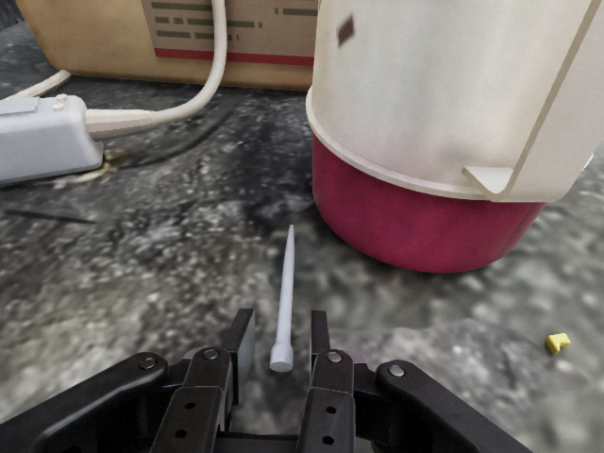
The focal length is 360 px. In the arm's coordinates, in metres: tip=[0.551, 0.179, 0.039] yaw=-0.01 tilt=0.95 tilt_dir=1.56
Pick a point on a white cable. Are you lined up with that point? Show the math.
White cable: pixel (24, 136)
Going straight down, the gripper lands at: (283, 334)
Offset right in the image ≈ -0.170 m
Offset up in the image ≈ 0.112 m
Image right, in the arm's axes = (cos(yaw), sin(yaw)) = (cos(-0.01), sin(-0.01)) = (1.000, -0.010)
Image up, in the arm's axes = (-sin(yaw), cos(yaw)) = (0.010, 1.000)
Move = offset right × image right + offset up × image up = -0.170 × (1.000, -0.010) + 0.112 × (0.010, 1.000) = (-0.169, 0.114) m
Goal = tip + move = (0.551, 0.179) + (-0.169, 0.114) = (0.382, 0.293) m
Distance to move = √((-0.169)² + 0.114²) = 0.204 m
Lined up (within 0.02 m)? 0.204 ≥ 0.02, so no
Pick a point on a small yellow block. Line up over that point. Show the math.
Small yellow block: pixel (555, 339)
Going straight down, the gripper lands at: (283, 334)
Offset right in the image ≈ 0.126 m
Offset up in the image ≈ 0.004 m
Image right, in the arm's axes = (cos(yaw), sin(yaw)) = (cos(-0.01), sin(-0.01)) = (1.000, -0.010)
Image up, in the arm's axes = (-sin(yaw), cos(yaw)) = (0.010, 1.000)
Move = offset right × image right + offset up × image up = 0.126 × (1.000, -0.010) + 0.004 × (0.010, 1.000) = (0.126, 0.003) m
Goal = tip + move = (0.551, 0.179) + (0.126, 0.003) = (0.677, 0.182) m
Distance to move = √(0.126² + 0.003²) = 0.126 m
Lined up before the move (within 0.02 m)? 0.126 ≥ 0.02, so no
